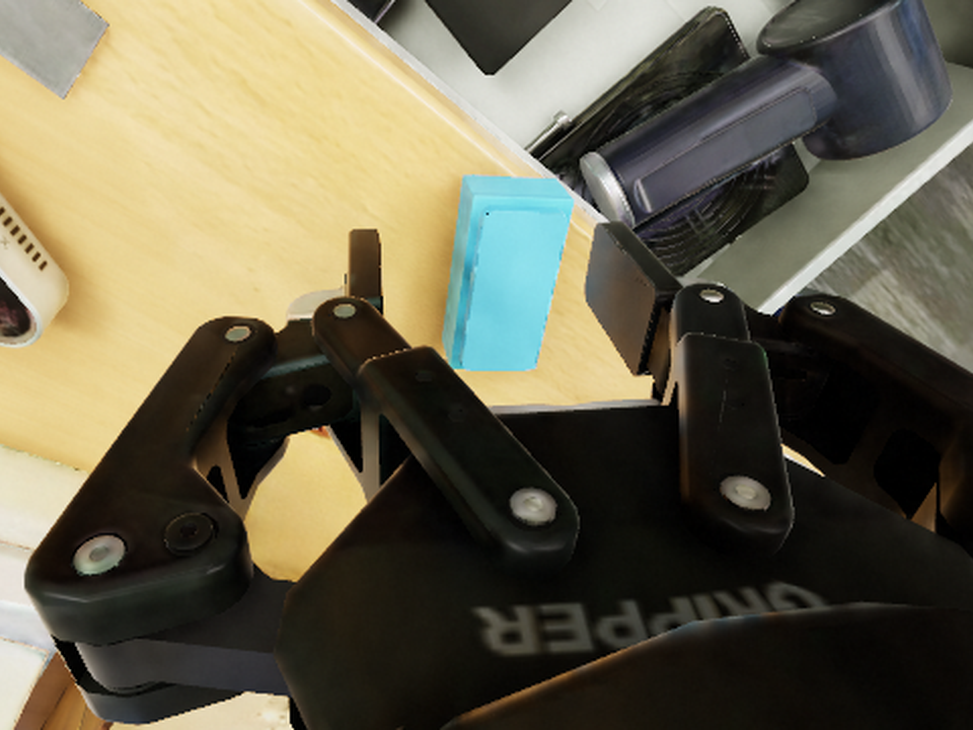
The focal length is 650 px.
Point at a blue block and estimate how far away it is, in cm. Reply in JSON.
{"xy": [477, 319], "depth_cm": 21.5}
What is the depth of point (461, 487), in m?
0.078
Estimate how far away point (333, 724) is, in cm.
6.2
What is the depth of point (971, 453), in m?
0.088
